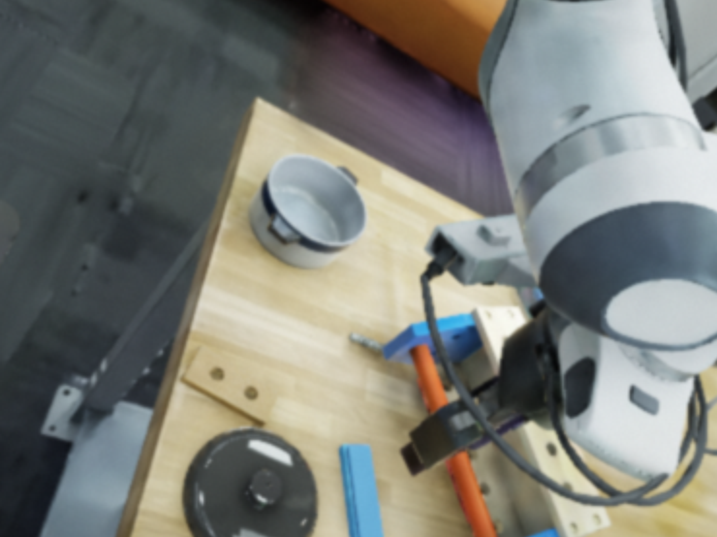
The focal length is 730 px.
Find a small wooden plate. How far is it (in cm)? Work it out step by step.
Location: (231, 400)
Opposite edges: (190, 362), (271, 408)
Size in pixels = √((271 − 190)² + (408 − 362)²) = 93 px
True size ≈ 8.7 cm
Distance = focal length × true size / size in pixels = 730 × 8.7 / 93 = 68.3 cm
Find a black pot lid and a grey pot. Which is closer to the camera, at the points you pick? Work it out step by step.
Black pot lid: at (270, 481), depth ≈ 62.9 cm
Grey pot: at (305, 202), depth ≈ 88.8 cm
Depths: 62.9 < 88.8
Closer: black pot lid
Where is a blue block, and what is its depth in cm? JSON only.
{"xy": [357, 473], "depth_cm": 70.7}
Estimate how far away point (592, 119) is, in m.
0.316
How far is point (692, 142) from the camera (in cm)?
31.3
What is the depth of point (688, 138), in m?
0.313
